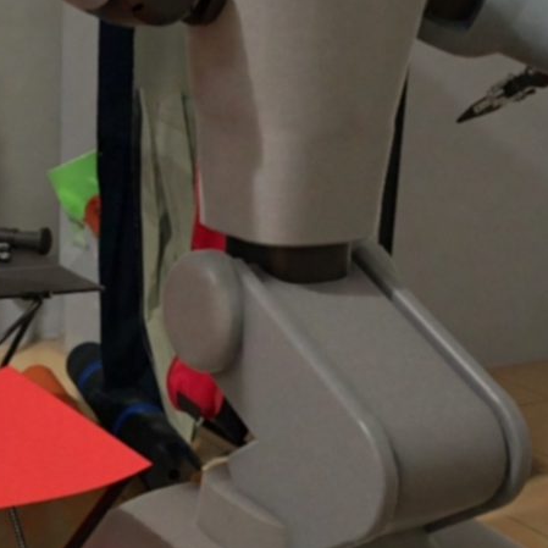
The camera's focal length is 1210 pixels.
The spot at <522, 541> or the spot at <221, 10>, farther from camera? Return JSON.
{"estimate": "spot at <522, 541>"}
The spot at <7, 79> or the spot at <355, 470>, farther from camera? Return JSON.
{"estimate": "spot at <7, 79>"}
What is the distance between the camera and the spot at <212, 261>? (in metres) Return JSON.
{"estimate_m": 1.37}
Distance of the spot at <221, 10> relative to the spot at <522, 541>? (in metres) Return JSON.
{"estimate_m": 1.23}
Give me the direct distance from the spot at <18, 405> to the spot at <7, 79>. (in metres) Return JSON.
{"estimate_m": 1.73}
In the actual world, the spot at <212, 261> is how far from the spot at <214, 90>? (in metres) Return JSON.
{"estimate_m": 0.19}
